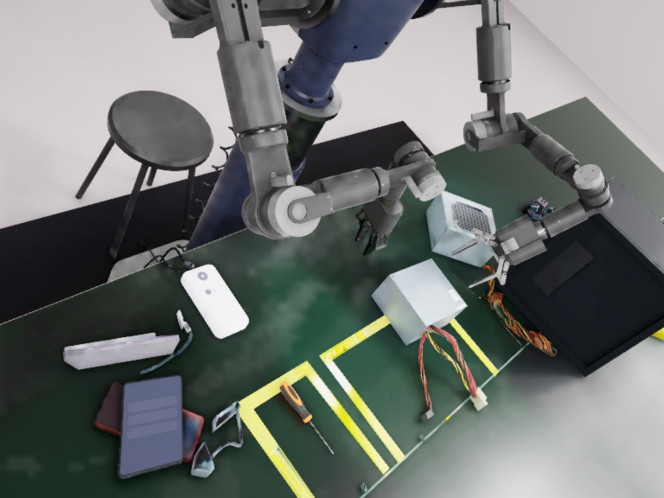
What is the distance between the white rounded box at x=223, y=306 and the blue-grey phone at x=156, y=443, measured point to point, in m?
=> 0.30
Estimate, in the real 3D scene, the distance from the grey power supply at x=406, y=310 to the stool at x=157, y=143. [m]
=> 0.94
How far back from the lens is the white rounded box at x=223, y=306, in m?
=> 1.24
